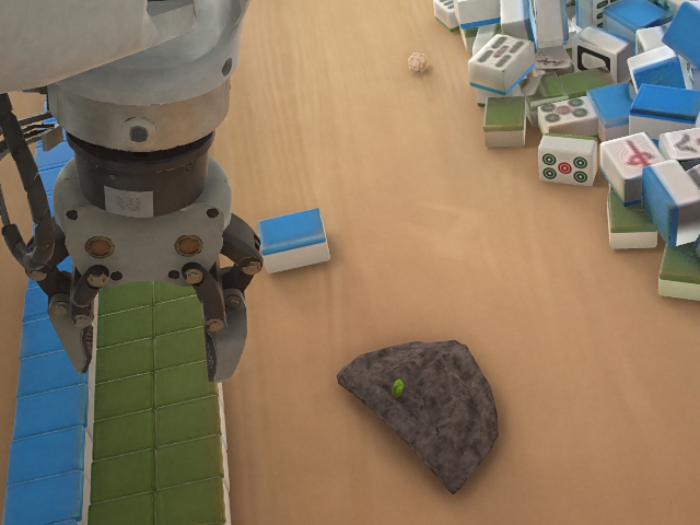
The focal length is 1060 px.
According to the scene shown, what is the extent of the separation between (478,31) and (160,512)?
0.453m

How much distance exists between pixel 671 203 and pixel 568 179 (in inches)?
4.33

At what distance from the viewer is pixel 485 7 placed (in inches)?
31.87

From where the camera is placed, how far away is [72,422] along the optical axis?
0.608m

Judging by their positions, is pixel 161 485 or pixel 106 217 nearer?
pixel 106 217

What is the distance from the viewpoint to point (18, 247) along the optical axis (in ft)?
1.384

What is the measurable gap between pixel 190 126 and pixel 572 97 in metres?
0.408

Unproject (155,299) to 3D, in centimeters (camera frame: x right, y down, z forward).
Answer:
(-12.3, 2.3, 67.6)

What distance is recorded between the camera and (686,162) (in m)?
0.652

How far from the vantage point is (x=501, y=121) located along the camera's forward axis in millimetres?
750

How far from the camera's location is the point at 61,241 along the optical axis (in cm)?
47.6

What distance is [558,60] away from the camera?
793 mm

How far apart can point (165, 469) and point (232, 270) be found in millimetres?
129

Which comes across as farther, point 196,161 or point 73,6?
point 196,161

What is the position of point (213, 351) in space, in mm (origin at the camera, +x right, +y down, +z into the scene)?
(-66, 43, 513)

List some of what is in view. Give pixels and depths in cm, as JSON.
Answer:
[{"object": "green tile", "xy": [143, 463], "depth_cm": 58.3}, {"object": "mahjong tile", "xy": [627, 165], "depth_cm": 66.2}, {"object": "blue tile", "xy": [72, 440], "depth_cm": 59.9}]

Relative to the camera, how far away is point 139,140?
0.417 metres

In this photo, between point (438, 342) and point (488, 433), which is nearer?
point (488, 433)
